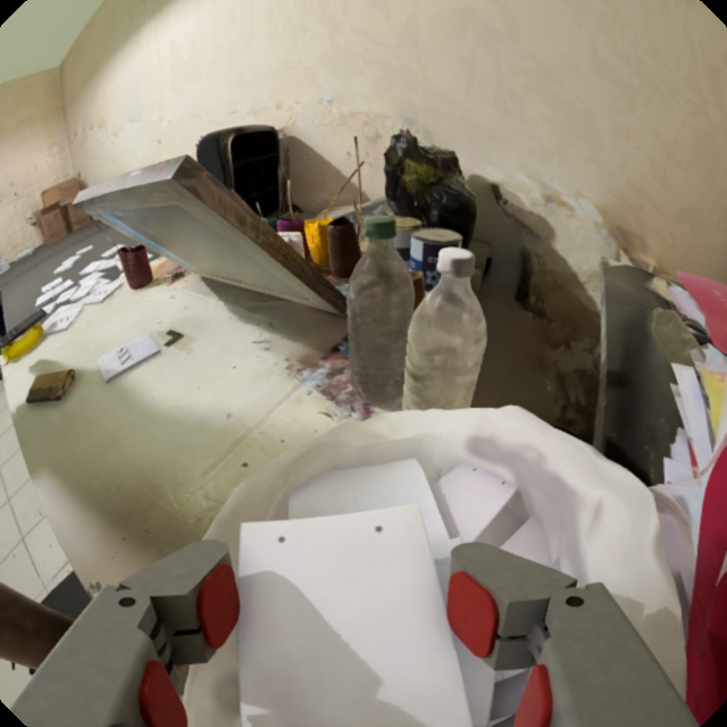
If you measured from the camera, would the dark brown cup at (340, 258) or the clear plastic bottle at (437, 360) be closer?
The clear plastic bottle
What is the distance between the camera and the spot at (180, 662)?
7.6 cm
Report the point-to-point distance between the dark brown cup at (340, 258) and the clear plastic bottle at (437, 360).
44.8 cm
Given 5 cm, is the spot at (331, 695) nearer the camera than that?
No
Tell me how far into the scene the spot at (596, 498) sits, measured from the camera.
15.3 cm
